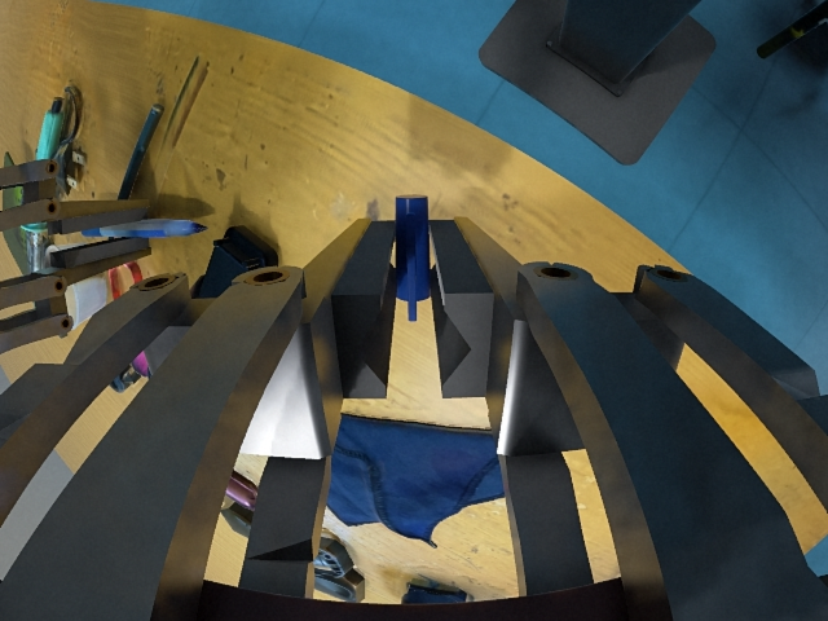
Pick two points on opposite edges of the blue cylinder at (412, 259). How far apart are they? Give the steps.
Actual span ≈ 3.7 cm
Edges: (412, 194), (412, 322)
Span in pixels = 322 - 194 = 128 px
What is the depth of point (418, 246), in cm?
10.7
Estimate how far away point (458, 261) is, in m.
0.072
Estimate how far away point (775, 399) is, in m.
0.022
